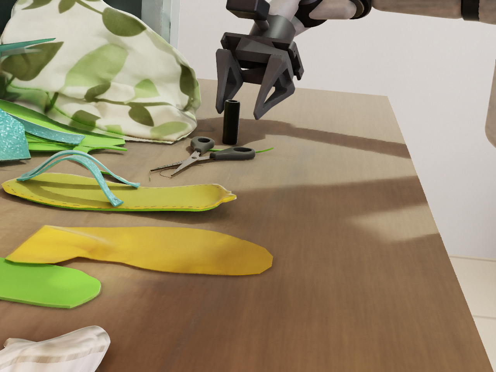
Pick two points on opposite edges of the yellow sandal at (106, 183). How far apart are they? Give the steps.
Actual size: about 20.4 cm
Opposite edges: (26, 172), (227, 201)
Size in the image = sqrt((227 - 26)^2 + (201 - 172)^2) = 203 px
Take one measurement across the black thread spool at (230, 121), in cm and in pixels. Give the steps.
Actual size: about 5.7 cm
Opposite edges: (229, 144), (232, 99)
Size in the image = sqrt((232 - 229)^2 + (144 - 99)^2) = 45 px
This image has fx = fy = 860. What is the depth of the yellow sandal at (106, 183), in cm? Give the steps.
Depth = focal length * actual size / size in the image = 860 * 20.4 / 203 = 86.4 cm
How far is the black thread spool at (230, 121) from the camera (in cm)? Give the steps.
Depth = focal length * actual size / size in the image = 860 * 5.7 / 45 = 108.9 cm
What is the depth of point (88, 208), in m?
0.805
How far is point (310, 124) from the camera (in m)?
1.245
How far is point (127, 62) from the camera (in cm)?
112.4
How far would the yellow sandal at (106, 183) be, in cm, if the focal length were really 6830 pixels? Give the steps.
Depth = focal length * actual size / size in the image = 6830 * 20.4 / 203 = 686.4 cm
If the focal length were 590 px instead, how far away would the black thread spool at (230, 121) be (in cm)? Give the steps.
Depth = focal length * actual size / size in the image = 590 * 5.7 / 45 = 74.7 cm
